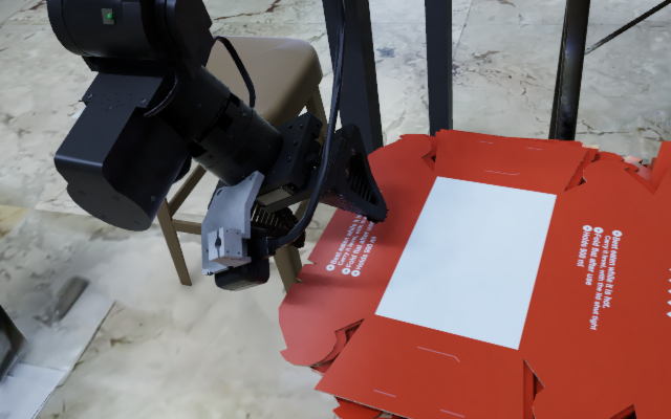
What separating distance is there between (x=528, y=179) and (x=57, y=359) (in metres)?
1.023

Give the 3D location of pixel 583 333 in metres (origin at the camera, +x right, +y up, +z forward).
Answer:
(0.167, -0.084, 0.429)

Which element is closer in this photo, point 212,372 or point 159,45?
point 159,45

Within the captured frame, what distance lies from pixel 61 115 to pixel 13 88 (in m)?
0.324

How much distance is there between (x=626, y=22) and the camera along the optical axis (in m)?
1.862

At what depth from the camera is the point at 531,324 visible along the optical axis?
0.440 metres

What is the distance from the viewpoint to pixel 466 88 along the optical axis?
5.656 ft

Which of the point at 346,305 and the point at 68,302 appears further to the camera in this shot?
the point at 68,302

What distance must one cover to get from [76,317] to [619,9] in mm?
1730

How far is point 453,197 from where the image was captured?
546 millimetres

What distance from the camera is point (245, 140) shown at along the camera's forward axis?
45.7cm

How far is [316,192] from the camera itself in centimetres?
41.5

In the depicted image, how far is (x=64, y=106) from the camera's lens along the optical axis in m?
1.973

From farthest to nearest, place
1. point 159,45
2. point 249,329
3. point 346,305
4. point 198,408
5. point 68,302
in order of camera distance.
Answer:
point 68,302 → point 249,329 → point 198,408 → point 346,305 → point 159,45

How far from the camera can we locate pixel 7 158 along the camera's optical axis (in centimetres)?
179.3

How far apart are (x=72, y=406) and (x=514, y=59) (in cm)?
141.2

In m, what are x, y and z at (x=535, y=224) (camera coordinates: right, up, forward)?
(0.160, -0.012, 0.509)
